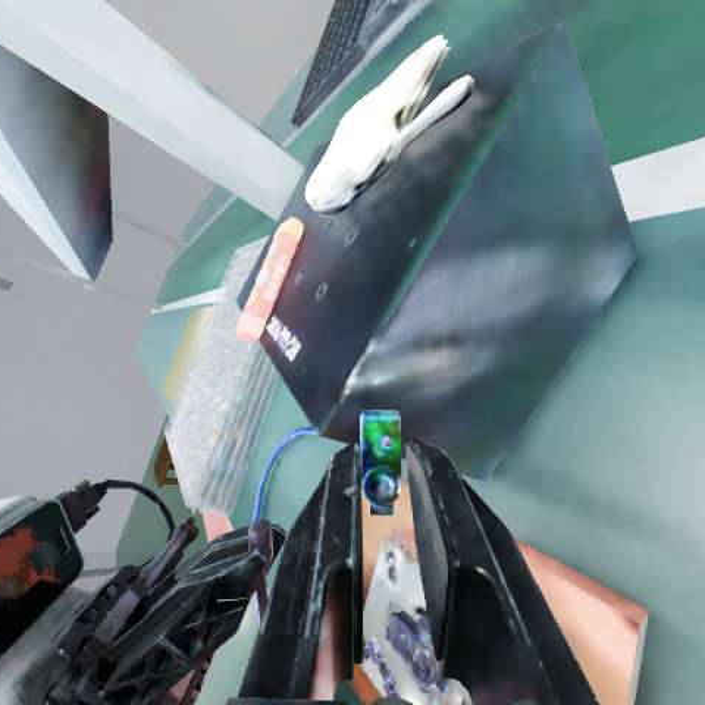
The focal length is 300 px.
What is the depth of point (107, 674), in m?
0.111
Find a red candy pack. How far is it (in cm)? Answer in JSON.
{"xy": [254, 325], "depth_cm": 17.3}
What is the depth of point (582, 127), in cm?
10.3
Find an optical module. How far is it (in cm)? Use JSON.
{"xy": [376, 485], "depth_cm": 9.5}
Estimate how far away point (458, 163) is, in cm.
9.7
